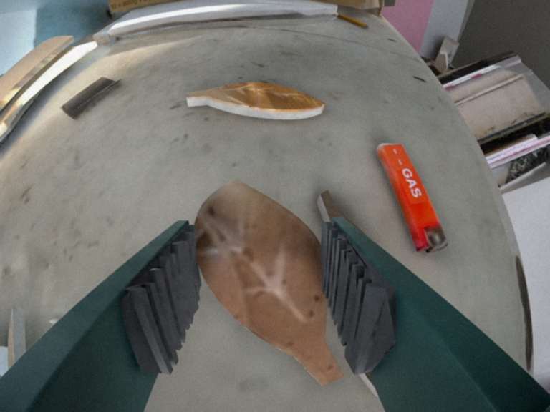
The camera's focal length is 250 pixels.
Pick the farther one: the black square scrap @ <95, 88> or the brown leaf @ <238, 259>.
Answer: black square scrap
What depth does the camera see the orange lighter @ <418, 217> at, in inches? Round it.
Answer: 5
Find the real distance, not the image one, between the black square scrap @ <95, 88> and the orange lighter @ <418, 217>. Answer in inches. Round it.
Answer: 14
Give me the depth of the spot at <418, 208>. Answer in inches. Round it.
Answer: 5
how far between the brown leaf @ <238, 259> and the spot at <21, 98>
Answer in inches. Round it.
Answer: 13
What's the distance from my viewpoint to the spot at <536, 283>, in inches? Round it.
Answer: 23
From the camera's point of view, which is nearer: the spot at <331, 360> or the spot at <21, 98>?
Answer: spot at <331, 360>
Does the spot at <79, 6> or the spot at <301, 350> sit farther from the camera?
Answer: spot at <79, 6>
